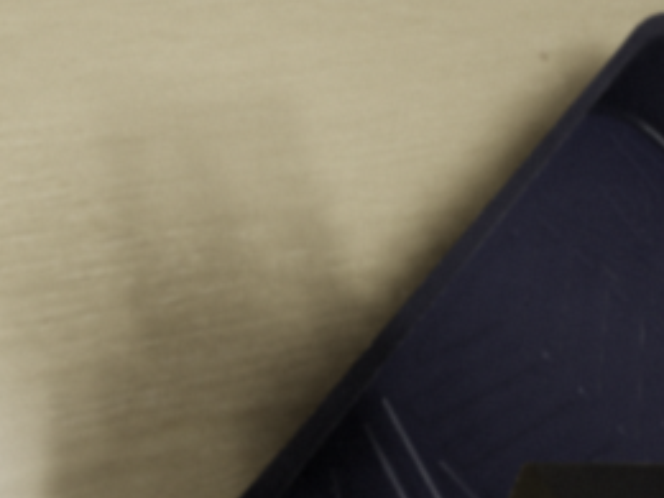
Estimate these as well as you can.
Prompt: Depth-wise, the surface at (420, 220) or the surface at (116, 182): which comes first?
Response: the surface at (116, 182)

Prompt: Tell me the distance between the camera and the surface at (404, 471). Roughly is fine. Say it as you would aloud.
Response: twenty-two centimetres

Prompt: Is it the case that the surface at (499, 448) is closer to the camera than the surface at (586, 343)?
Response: yep

